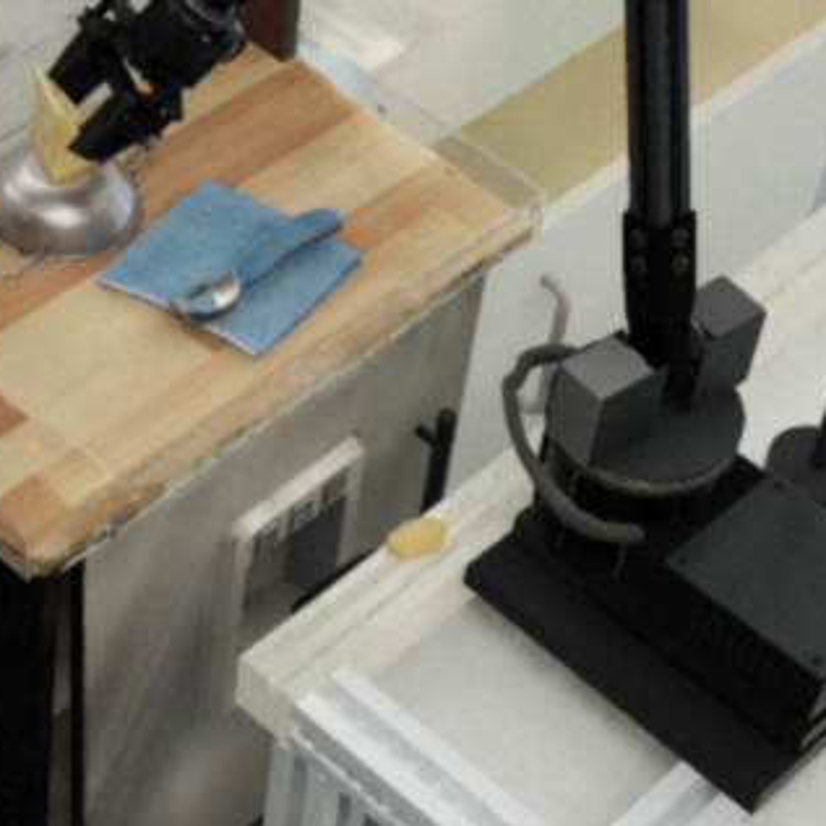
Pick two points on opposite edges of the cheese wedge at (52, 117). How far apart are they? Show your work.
True span ≈ 5.9 cm
Endpoints: (34, 76), (78, 176)
Span in pixels = √((78 - 34)² + (176 - 76)²) = 109 px
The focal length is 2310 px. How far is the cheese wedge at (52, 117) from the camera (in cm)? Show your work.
Depth = focal length × true span / span in pixels = 2310 × 5.9 / 109 = 125.0 cm
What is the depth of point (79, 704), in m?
1.331
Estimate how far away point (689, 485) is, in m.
1.100
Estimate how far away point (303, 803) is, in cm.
117.7
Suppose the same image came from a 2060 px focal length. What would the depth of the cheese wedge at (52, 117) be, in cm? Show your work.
Depth = focal length × true span / span in pixels = 2060 × 5.9 / 109 = 111.5 cm
